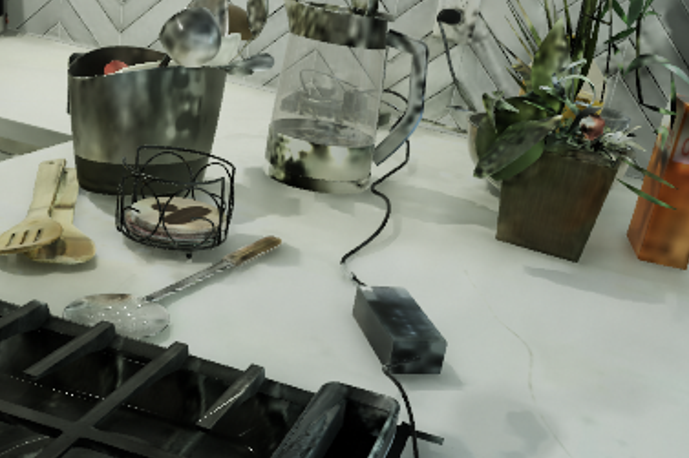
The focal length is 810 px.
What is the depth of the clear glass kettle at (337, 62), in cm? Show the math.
True span ≈ 19.9 cm
Opposite edges: (283, 57), (427, 72)
Apparent span = sqrt((427 - 283)^2 + (72 - 57)^2) = 145 px
Depth = focal length * true span / apparent span = 810 * 19.9 / 145 = 111.2 cm
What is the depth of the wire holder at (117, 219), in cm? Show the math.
True span ≈ 11.8 cm
Opposite edges: (118, 190), (233, 207)
Apparent span = sqrt((233 - 118)^2 + (207 - 190)^2) = 116 px
Depth = focal length * true span / apparent span = 810 * 11.8 / 116 = 82.4 cm
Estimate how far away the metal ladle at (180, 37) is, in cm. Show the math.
True span ≈ 6.4 cm
Opposite edges: (159, 37), (220, 37)
Apparent span = 220 - 159 = 61 px
Depth = focal length * true span / apparent span = 810 * 6.4 / 61 = 85.0 cm
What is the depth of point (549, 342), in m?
0.80
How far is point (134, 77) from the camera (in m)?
0.90
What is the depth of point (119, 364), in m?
0.61
